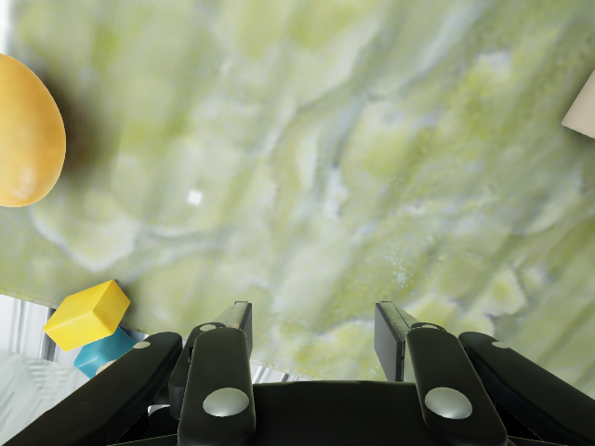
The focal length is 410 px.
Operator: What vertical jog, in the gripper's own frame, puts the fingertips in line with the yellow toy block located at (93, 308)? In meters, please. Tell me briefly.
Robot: Shift 0.018 m down.
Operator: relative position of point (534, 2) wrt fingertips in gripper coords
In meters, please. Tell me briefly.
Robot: Roughly 0.101 m right, 0.132 m up and 0.046 m forward.
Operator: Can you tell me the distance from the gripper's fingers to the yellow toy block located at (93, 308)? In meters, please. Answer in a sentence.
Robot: The fingertips are 0.134 m from the yellow toy block located at (93, 308).
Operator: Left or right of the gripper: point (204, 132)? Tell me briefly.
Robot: My answer: left.
